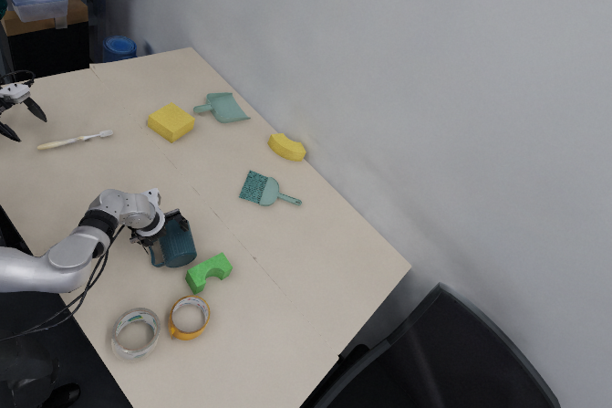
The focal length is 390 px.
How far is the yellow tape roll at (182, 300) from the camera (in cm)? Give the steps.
Actual size ≈ 8.7 cm
Edge pixels: (168, 318), (209, 318)
Size in pixels = 209 - 168 = 41 px
Depth = focal length × actual size / size in pixels = 390 × 8.7 / 41 = 82.8 cm
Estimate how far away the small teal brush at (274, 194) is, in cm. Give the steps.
Actual size ≈ 19.1 cm
Edge pixels: (244, 183), (300, 204)
Size in pixels = √((300 - 244)² + (204 - 183)²) = 60 px
Depth = focal length × actual size / size in pixels = 390 × 19.1 / 60 = 124.2 cm
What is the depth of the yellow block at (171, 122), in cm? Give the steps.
Actual size ≈ 11.5 cm
Edge pixels: (155, 111), (186, 133)
Size in pixels = √((186 - 155)² + (133 - 111)²) = 38 px
Depth = focal length × actual size / size in pixels = 390 × 11.5 / 38 = 118.0 cm
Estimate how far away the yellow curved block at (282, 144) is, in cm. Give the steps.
Actual size ≈ 13.8 cm
Edge pixels: (269, 138), (304, 155)
Size in pixels = √((304 - 269)² + (155 - 138)²) = 39 px
Depth = focal length × actual size / size in pixels = 390 × 13.8 / 39 = 138.0 cm
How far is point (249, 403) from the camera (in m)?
0.844
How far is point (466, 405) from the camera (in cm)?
115.5
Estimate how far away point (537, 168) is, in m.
0.915
